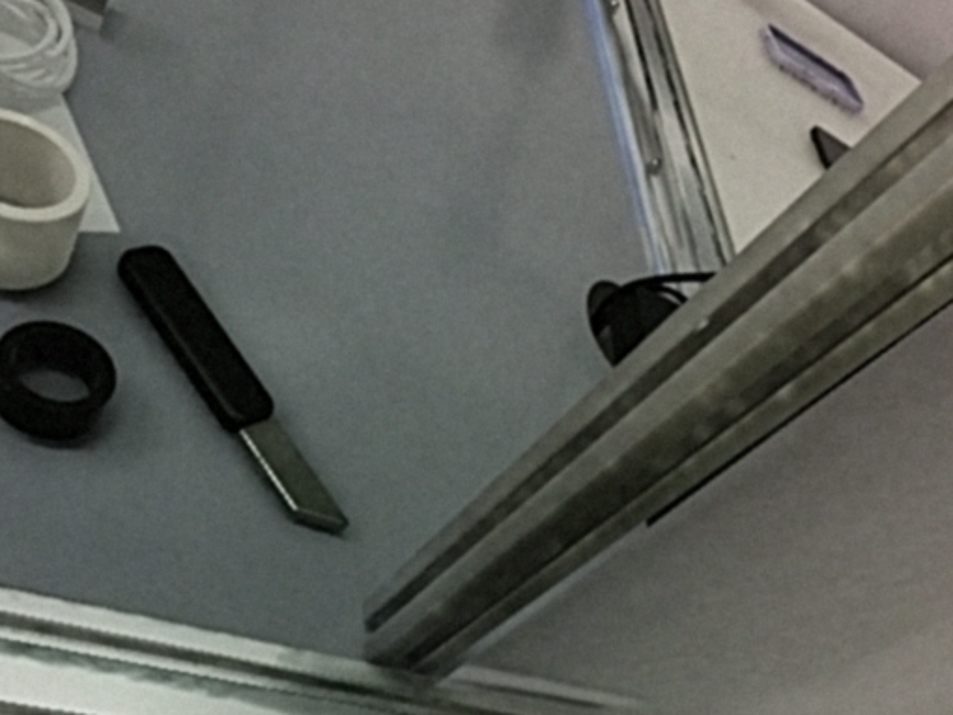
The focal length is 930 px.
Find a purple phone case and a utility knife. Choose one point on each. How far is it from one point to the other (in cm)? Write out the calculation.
Purple phone case: at (836, 84), depth ≈ 114.5 cm
Utility knife: at (270, 443), depth ≈ 39.4 cm
Offset across the image ≈ 75.1 cm
Depth offset = 114.5 − 39.4 = 75.1 cm
Straight-line distance = √(offset across the image² + depth offset²) = √(75.1² + 75.1²) = 106.2 cm
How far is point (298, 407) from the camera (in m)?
0.425
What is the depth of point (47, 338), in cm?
35.9
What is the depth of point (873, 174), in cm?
20.5
